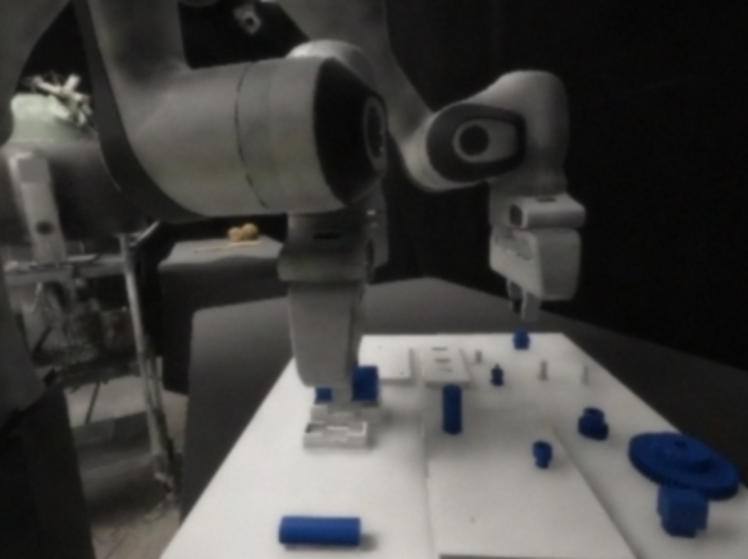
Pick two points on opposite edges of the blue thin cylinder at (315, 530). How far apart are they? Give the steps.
Physical size ~ 5.1 cm
Endpoints: (279, 529), (361, 532)
Size in the image = sqrt((361 - 279)**2 + (532 - 529)**2) = 82 px
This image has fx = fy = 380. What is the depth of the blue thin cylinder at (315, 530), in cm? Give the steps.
Distance = focal length * physical size / size in the image = 380 * 5.1 / 82 = 23.6 cm
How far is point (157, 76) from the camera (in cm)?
23.1
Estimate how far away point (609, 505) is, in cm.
25.7
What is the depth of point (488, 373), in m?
0.45
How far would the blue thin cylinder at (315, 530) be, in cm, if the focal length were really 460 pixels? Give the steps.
Distance = focal length * physical size / size in the image = 460 * 5.1 / 82 = 28.6 cm
